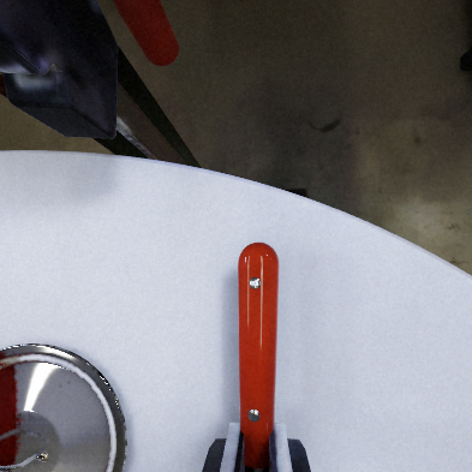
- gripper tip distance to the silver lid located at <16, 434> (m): 0.120
